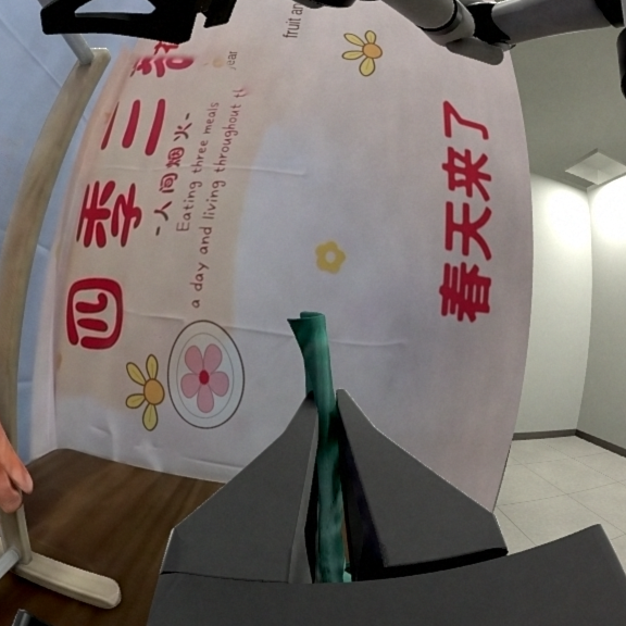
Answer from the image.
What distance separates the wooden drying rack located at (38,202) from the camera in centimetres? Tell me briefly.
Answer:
About 18.2 centimeters.
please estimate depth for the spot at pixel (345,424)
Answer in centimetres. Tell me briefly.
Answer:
Looks like 8.3 centimeters.
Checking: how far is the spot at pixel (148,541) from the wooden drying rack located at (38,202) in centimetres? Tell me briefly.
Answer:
~34.4 centimeters
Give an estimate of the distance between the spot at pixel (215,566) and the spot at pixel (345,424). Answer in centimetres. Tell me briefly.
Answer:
Best guess: 5.1 centimeters.
